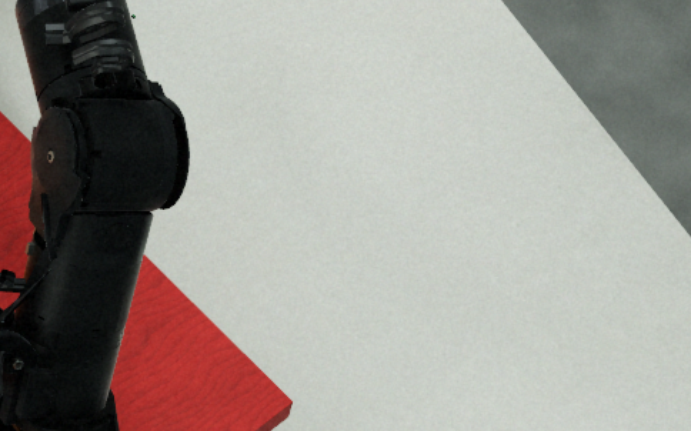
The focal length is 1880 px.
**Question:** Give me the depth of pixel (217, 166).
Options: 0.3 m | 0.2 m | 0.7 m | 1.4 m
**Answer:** 1.4 m

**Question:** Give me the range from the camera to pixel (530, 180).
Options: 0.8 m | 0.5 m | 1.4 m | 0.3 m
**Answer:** 1.4 m

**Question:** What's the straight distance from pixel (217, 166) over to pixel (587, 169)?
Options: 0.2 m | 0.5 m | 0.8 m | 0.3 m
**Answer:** 0.3 m

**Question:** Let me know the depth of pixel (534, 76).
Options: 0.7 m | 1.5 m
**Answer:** 1.5 m

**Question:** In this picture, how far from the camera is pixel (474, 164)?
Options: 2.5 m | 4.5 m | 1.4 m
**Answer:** 1.4 m

